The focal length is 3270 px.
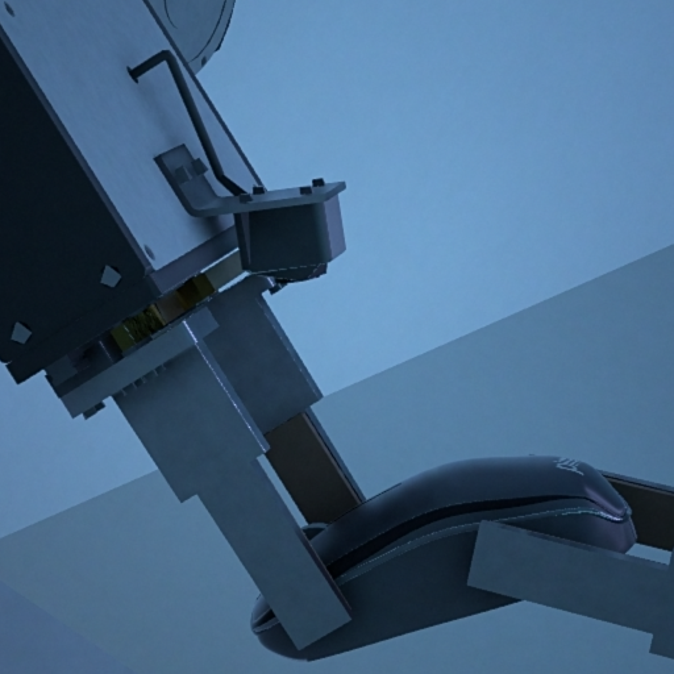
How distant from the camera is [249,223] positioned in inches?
32.93

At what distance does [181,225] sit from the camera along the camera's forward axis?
2.704 ft

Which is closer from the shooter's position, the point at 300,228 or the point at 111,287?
the point at 111,287

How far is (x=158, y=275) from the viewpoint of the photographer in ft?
2.58

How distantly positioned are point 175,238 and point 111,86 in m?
0.05

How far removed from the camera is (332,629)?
0.82 meters

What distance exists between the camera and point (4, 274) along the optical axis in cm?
78.6

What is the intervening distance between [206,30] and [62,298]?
403 millimetres

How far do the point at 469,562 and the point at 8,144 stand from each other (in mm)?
157

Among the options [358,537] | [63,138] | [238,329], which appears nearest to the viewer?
[63,138]

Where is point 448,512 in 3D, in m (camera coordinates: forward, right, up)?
(0.825, 0.028, -0.044)

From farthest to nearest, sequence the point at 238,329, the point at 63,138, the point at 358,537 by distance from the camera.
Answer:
1. the point at 238,329
2. the point at 358,537
3. the point at 63,138

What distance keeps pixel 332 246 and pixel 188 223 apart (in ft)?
0.12

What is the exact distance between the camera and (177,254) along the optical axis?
2.650 feet

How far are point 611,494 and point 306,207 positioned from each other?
107 millimetres

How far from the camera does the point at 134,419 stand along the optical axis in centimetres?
82.0

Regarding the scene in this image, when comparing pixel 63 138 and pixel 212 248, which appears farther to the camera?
pixel 212 248

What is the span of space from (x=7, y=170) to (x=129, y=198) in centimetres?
3.3

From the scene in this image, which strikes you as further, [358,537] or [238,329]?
[238,329]

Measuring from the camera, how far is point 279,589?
0.82m

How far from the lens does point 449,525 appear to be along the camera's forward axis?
82.5cm

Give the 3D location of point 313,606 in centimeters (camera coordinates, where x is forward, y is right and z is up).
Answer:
(82.2, -0.6, -6.8)

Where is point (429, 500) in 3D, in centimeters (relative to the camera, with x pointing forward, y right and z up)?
(82.9, 2.4, -4.2)
